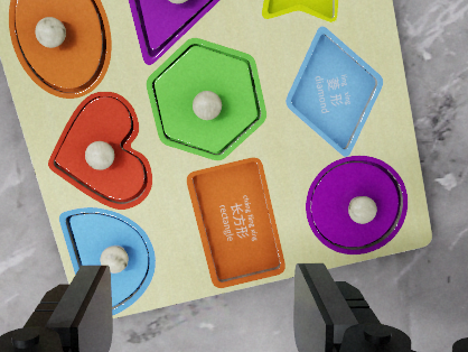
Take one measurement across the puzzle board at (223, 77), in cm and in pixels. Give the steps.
Real size ≈ 17.9 cm
Opposite edges: (20, 124), (398, 37)
Apparent size = sqrt((398 - 20)^2 + (124 - 37)^2) = 388 px
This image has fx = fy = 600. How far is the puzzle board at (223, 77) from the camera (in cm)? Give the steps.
Distance = focal length * real size / apparent size = 600 * 17.9 / 388 = 27.7 cm
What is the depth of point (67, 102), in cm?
27.9
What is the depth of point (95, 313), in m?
0.136
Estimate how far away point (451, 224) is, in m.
0.301
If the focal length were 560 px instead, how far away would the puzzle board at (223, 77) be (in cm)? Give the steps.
Distance = focal length * real size / apparent size = 560 * 17.9 / 388 = 25.8 cm
